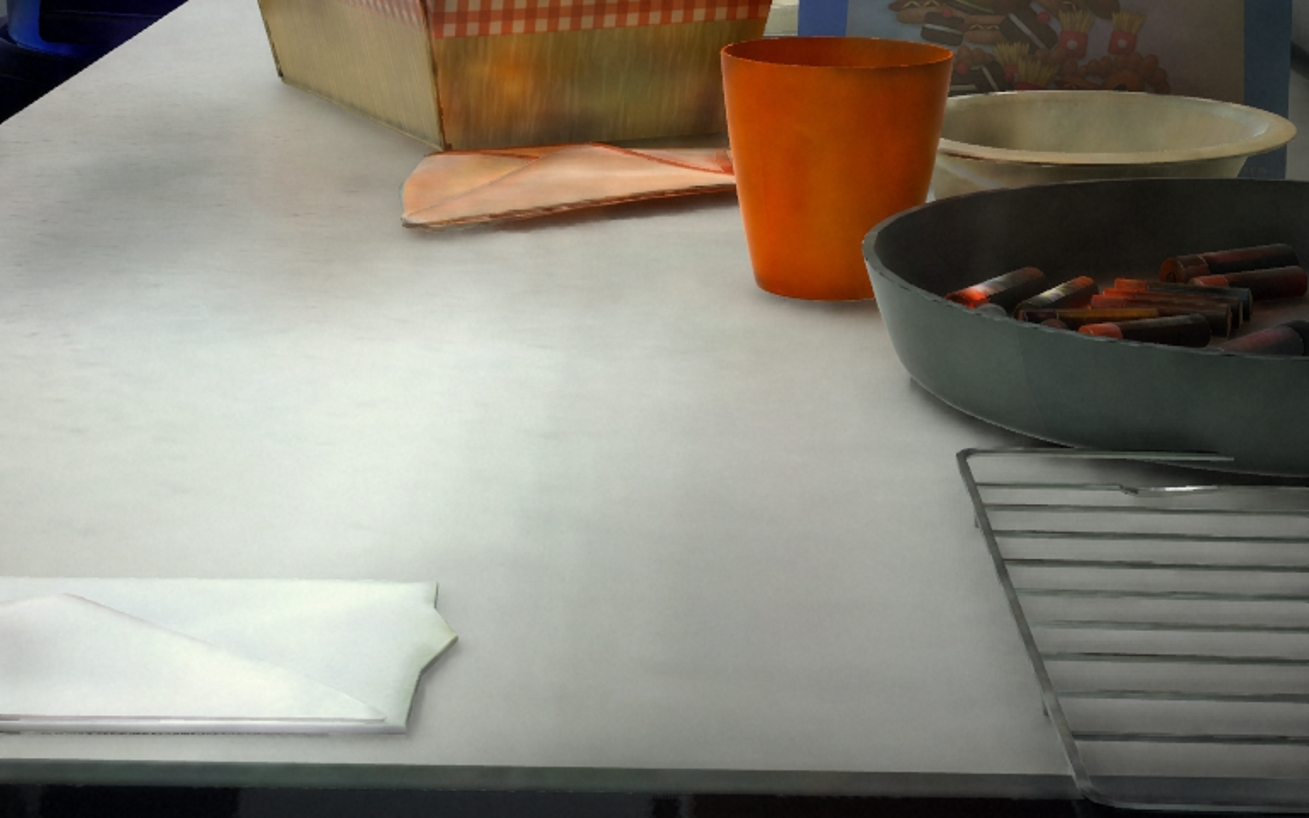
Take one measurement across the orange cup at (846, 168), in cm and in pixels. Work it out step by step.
Physical span: about 6.7 cm
Endpoints: (732, 168), (933, 168)
Apparent span = 933 - 732 = 201 px
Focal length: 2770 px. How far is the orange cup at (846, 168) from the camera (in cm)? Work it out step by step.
Distance from the camera = focal length * physical span / apparent span = 2770 * 6.7 / 201 = 92.3 cm
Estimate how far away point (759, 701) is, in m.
0.574
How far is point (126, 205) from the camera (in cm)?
107.5
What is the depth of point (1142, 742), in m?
0.554
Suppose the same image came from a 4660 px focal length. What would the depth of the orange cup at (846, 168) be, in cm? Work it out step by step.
Distance from the camera = focal length * physical span / apparent span = 4660 * 6.7 / 201 = 155.3 cm
